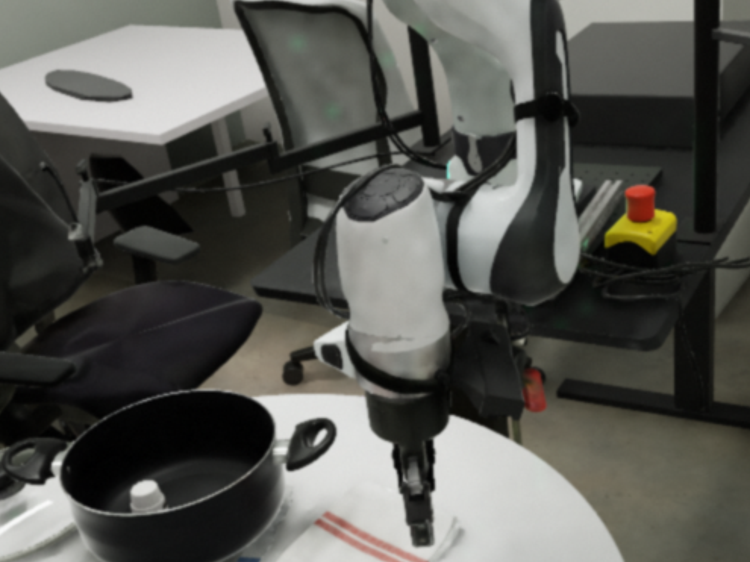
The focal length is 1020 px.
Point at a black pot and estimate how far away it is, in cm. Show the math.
Pixel: (226, 506)
Edge pixels: (73, 517), (336, 430)
Size in the image = sqrt((336 - 73)**2 + (517 - 430)**2) = 277 px
Physical size ~ 29.4 cm
Distance from the camera = focal length * physical size / size in the image = 1020 * 29.4 / 277 = 108.3 cm
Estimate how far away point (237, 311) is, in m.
2.22
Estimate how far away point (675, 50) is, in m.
1.87
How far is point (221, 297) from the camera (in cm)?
229.7
